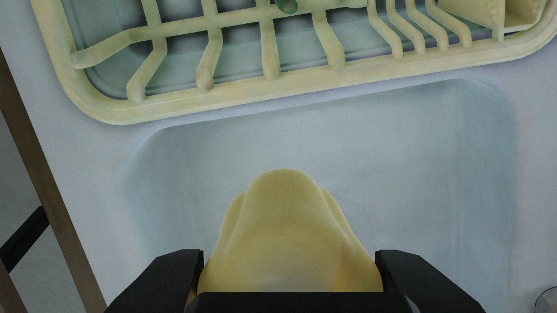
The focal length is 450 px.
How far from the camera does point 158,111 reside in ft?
0.553

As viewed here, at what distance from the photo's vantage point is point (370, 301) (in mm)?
53

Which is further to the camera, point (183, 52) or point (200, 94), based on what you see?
point (183, 52)

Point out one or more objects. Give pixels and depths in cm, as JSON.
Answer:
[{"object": "yellow dish rack", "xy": [50, 17], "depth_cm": 15.4}]

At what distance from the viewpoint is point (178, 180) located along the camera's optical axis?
0.250 metres

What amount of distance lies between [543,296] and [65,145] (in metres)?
0.225

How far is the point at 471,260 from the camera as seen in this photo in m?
0.258

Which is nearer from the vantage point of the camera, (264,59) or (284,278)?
(284,278)

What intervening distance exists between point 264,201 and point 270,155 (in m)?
0.126

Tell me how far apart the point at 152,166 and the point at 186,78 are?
0.196 ft

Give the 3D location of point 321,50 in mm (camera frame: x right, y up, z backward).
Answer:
(17, 43, -183)

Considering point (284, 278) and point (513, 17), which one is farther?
point (513, 17)

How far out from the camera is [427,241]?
273mm

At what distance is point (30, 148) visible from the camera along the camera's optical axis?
11.16 inches

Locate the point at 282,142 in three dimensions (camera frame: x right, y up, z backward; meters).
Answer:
(0.002, 0.008, -0.246)

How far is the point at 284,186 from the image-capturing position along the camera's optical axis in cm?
13.1

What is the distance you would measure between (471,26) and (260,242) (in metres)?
0.126

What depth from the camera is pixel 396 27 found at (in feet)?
0.624
